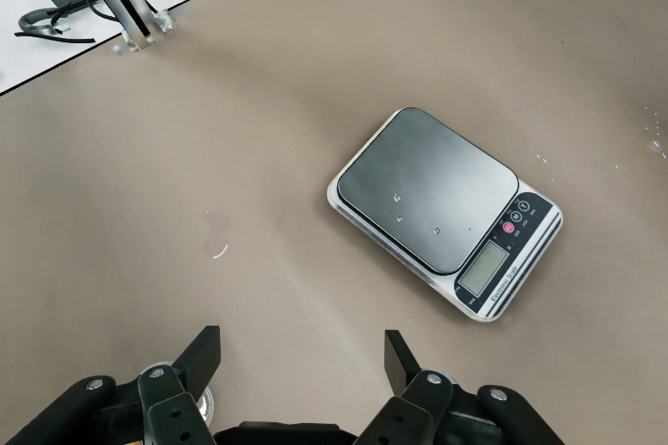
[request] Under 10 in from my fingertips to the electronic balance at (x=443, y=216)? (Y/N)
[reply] Y
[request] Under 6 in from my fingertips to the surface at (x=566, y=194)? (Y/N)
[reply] N
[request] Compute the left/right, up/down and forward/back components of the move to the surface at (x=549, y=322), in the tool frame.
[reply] right 9.2 in / down 1.8 in / forward 4.5 in
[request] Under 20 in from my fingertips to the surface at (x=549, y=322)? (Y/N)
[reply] Y
